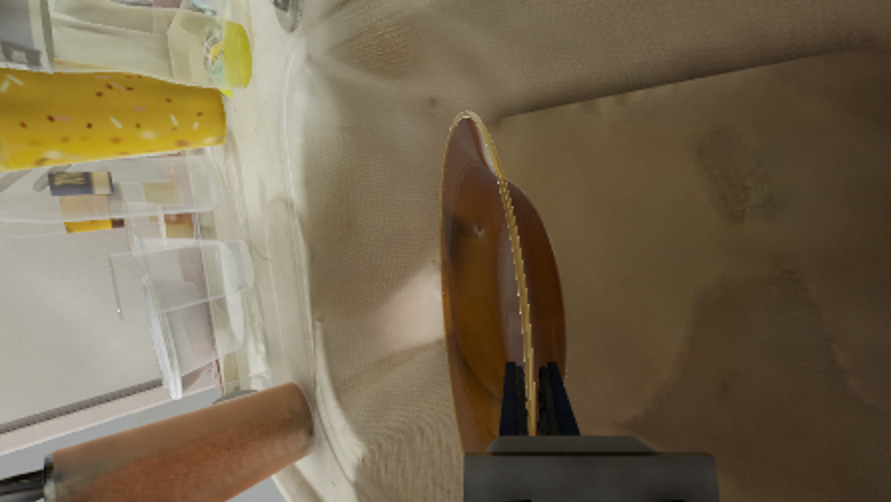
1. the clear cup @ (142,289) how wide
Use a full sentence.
To fit around the clear cup @ (142,289), the fingers should spread 6.1 centimetres.
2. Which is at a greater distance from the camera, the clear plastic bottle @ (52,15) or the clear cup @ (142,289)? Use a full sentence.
Between the clear plastic bottle @ (52,15) and the clear cup @ (142,289), the one lying at greater depth is the clear cup.
